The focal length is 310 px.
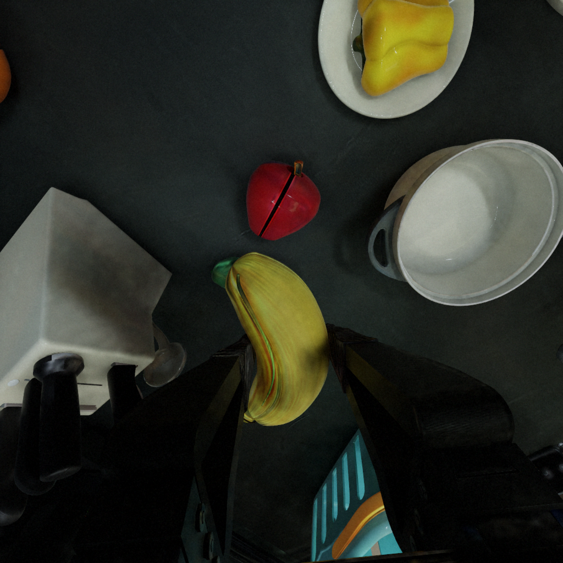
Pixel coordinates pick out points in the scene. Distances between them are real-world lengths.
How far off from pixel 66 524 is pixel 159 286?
276 mm

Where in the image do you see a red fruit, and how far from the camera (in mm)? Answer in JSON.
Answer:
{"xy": [262, 185], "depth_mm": 205}

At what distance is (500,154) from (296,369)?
0.725 feet

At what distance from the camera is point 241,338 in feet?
0.44

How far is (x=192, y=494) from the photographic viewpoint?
0.208ft

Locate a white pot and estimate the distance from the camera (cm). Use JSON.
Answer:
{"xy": [461, 214], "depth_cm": 26.3}

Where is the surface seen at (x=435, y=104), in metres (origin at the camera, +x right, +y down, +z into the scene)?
(0.113, -0.130, 0.229)

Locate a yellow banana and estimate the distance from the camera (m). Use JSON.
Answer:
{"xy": [258, 278], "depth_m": 0.112}

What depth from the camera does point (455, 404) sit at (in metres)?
0.07

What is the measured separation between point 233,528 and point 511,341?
45.5cm

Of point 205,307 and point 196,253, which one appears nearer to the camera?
point 196,253

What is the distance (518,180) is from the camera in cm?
23.5

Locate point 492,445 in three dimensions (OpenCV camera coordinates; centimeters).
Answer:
(4.5, 3.5, 6.6)

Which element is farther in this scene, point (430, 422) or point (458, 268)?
point (458, 268)

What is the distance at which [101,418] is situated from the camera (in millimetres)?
354

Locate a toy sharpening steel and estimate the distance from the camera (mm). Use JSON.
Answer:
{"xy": [56, 374], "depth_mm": 154}

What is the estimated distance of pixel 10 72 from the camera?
19.8cm

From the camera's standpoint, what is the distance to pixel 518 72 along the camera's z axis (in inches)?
8.74

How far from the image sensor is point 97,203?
9.89 inches

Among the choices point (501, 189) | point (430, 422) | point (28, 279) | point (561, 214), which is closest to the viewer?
point (430, 422)

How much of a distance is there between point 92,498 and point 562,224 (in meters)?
0.50
